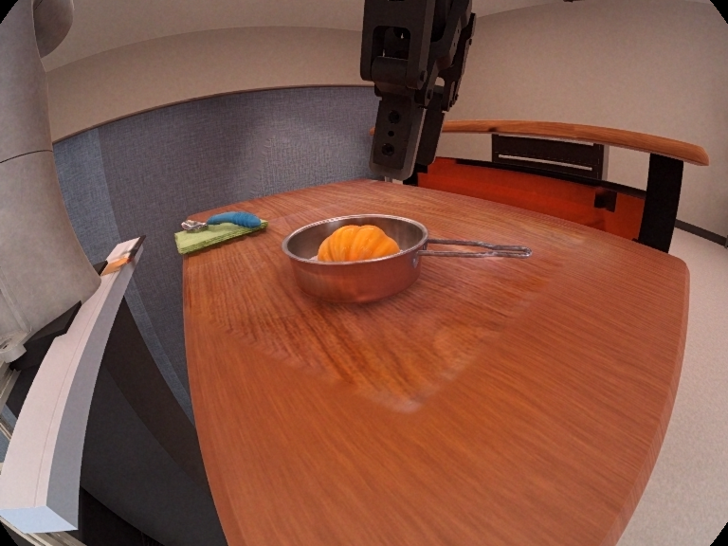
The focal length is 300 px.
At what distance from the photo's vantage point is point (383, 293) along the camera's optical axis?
17.6 centimetres

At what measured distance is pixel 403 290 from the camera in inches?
7.25

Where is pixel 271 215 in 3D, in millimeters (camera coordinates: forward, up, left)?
(409, 81, 130)

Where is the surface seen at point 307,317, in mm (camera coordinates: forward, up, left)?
(170, -25, 32)

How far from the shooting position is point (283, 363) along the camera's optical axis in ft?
0.442

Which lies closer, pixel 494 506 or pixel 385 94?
pixel 494 506

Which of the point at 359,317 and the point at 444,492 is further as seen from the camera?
the point at 359,317

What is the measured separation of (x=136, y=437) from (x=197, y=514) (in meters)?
0.178

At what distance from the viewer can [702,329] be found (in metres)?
0.807

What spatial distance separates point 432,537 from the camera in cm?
6.0

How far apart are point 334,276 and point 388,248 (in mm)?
45

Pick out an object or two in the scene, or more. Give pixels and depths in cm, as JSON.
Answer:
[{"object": "spoon", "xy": [243, 216], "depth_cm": 31.7}, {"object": "silver metal pan", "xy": [405, 267], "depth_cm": 17.7}]

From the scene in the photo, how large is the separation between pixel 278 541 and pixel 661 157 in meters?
0.484

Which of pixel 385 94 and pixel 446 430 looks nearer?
pixel 446 430

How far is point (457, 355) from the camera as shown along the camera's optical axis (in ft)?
0.428

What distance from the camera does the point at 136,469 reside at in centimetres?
21.1

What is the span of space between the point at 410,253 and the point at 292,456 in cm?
12.6

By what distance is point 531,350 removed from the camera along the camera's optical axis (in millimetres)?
126
